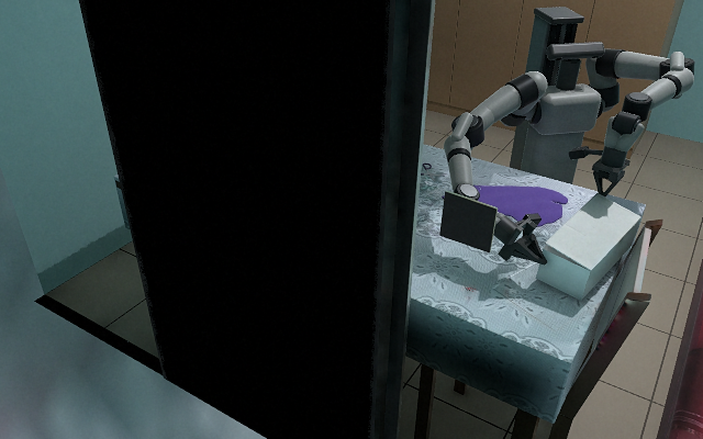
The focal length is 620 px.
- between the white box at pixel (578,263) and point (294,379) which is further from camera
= point (294,379)
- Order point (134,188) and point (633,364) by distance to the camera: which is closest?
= point (134,188)
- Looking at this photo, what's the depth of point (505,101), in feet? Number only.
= 5.8
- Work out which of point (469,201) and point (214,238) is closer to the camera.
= point (469,201)
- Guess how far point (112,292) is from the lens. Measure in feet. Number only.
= 8.7
